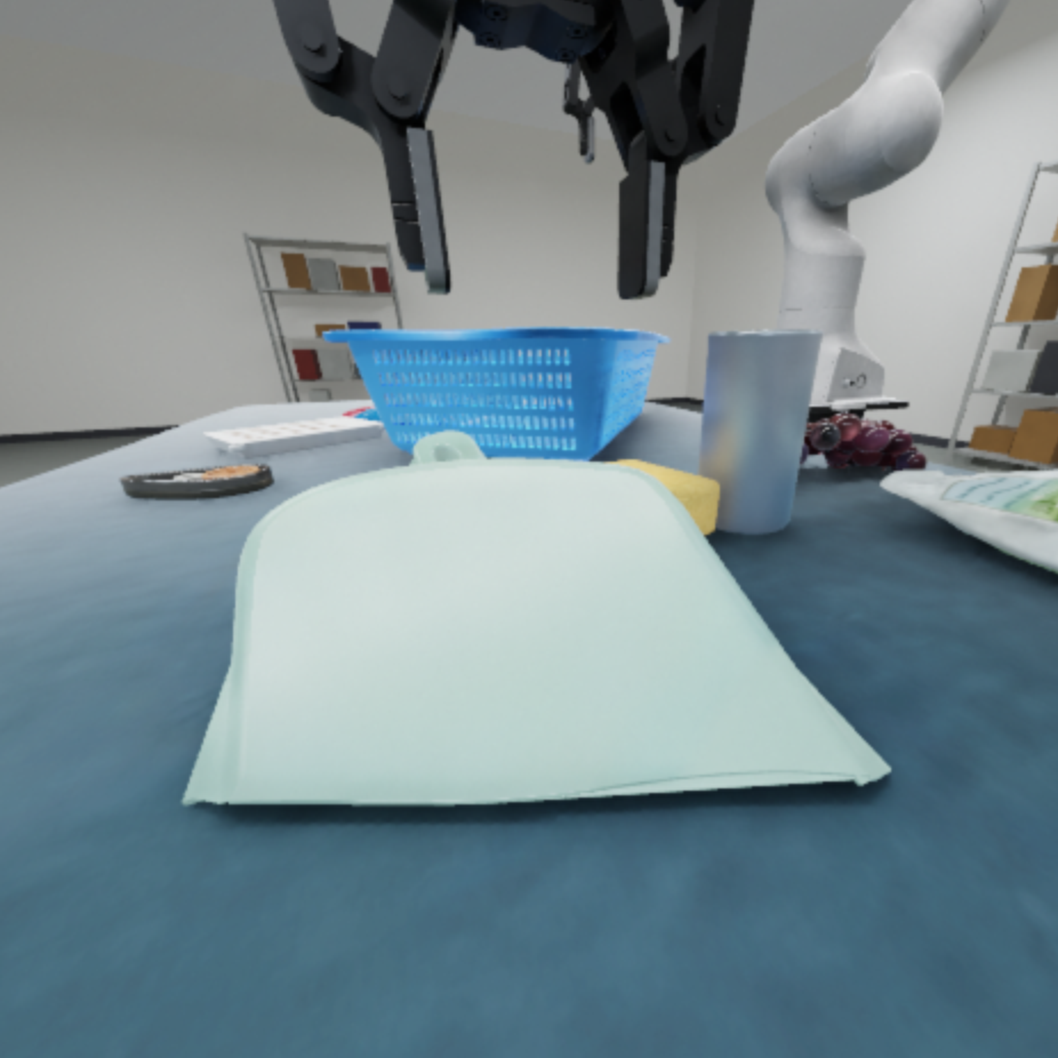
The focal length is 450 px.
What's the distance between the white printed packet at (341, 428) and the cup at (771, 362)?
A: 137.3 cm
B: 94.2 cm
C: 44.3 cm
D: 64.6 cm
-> C
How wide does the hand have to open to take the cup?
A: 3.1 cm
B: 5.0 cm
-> B
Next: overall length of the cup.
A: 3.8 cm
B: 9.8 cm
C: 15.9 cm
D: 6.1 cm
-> B
